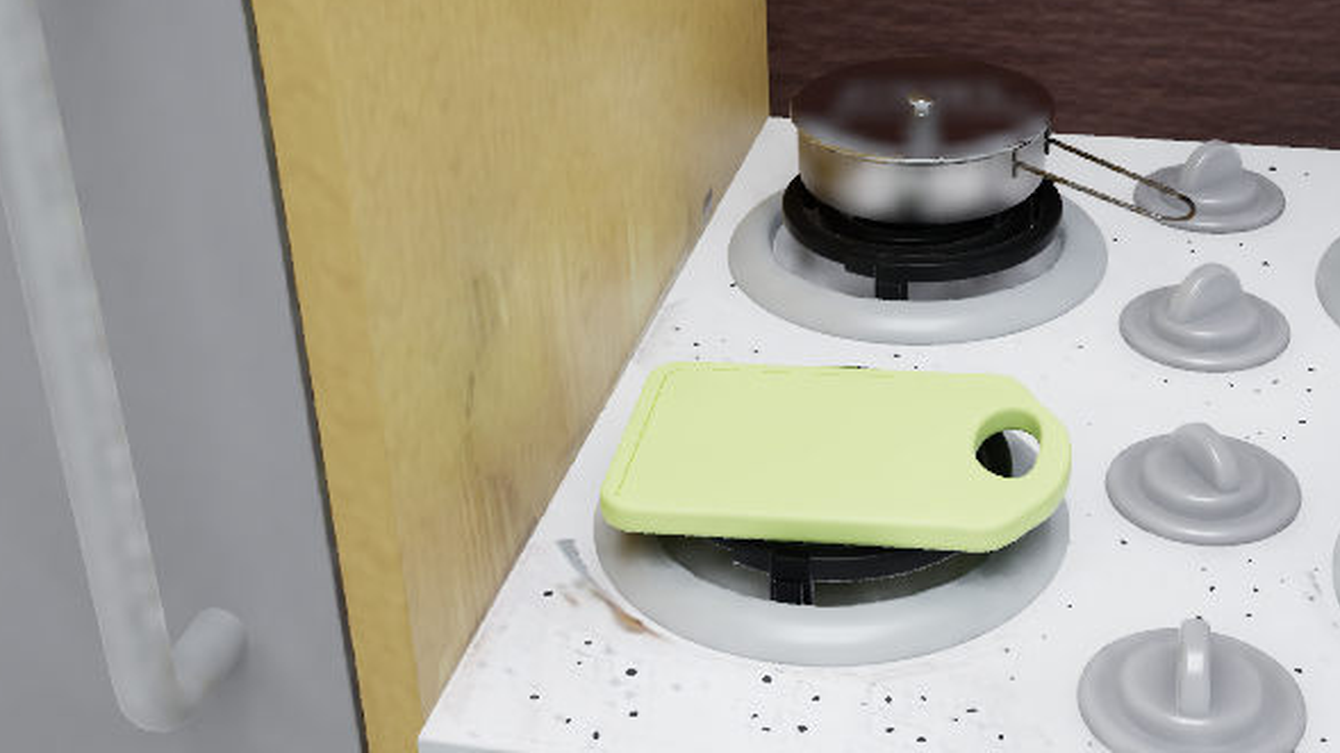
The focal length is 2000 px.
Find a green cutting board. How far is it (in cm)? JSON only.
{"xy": [831, 474], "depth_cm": 51.7}
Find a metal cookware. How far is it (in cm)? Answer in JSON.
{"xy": [961, 108], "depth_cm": 68.7}
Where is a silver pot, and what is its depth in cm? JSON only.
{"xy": [947, 196], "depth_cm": 65.1}
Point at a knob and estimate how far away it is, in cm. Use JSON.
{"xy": [1252, 494], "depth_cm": 53.9}
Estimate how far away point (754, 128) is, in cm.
78.0
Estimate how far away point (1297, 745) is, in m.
0.459
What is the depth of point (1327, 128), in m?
0.749
